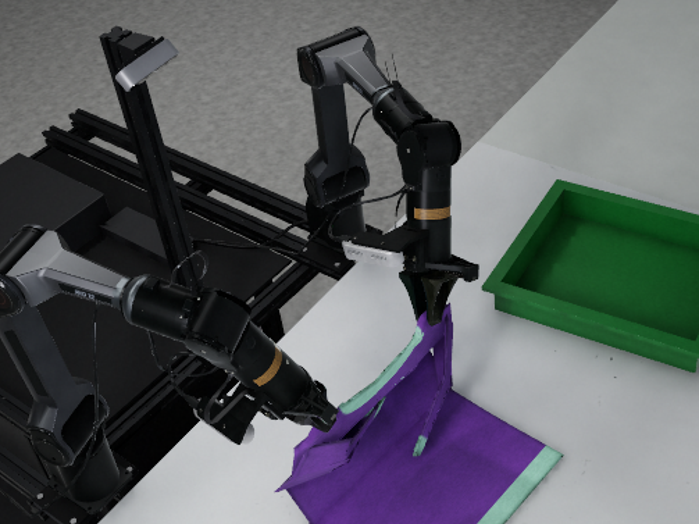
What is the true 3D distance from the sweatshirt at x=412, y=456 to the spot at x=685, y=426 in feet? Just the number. 1.2
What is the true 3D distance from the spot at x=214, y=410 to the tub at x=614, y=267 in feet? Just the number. 2.5
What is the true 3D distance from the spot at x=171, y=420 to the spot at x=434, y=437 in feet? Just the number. 2.1
